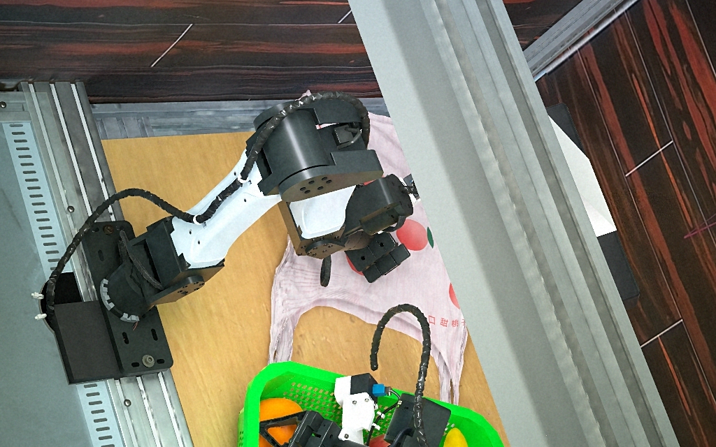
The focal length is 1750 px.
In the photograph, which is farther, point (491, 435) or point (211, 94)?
point (211, 94)

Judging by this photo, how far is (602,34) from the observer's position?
8.420ft

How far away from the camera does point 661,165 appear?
247.3 cm

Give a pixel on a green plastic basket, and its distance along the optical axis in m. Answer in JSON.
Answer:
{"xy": [273, 374], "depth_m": 2.105}

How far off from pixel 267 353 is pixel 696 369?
62.4cm

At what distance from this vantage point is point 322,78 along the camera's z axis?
250.8cm

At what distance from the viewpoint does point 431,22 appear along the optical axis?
4.052 feet

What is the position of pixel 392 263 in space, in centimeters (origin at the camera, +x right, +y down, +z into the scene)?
(4.5, 5.2, 227.3)

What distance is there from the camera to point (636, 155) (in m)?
2.515

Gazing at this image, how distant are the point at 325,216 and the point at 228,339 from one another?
270mm

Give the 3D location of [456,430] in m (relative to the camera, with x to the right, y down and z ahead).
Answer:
(0.124, 0.263, 2.223)

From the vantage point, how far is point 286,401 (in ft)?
7.002

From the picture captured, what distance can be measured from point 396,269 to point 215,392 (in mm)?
348

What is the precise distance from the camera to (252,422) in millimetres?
2058

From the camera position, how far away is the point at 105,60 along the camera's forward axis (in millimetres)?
2244

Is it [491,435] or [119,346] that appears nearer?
[119,346]

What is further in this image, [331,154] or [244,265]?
[244,265]

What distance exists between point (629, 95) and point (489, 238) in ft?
4.495
